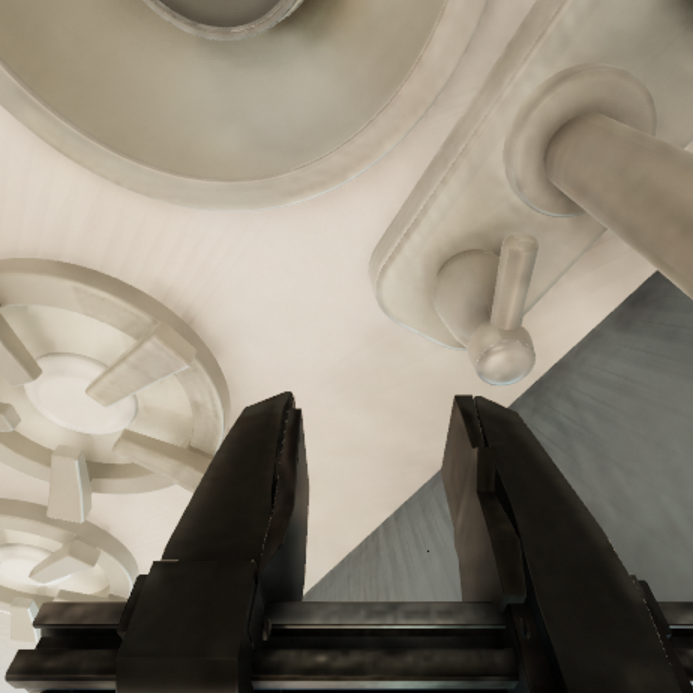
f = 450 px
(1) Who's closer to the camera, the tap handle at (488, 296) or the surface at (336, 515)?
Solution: the tap handle at (488, 296)
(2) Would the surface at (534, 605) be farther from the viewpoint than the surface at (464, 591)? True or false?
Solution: false
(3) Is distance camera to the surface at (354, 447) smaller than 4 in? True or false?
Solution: false
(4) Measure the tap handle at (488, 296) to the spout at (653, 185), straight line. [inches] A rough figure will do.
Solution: 2 in
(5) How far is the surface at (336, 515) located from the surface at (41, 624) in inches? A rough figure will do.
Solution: 8 in
